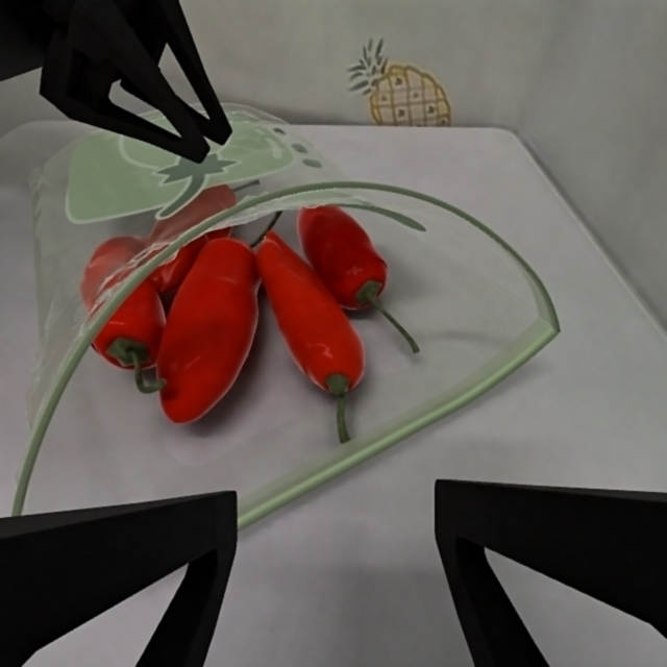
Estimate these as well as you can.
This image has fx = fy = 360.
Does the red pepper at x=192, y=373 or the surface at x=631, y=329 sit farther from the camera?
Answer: The surface at x=631, y=329
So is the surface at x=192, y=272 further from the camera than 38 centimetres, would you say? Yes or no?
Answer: No
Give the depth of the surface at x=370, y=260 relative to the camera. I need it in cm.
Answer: 21.1 centimetres
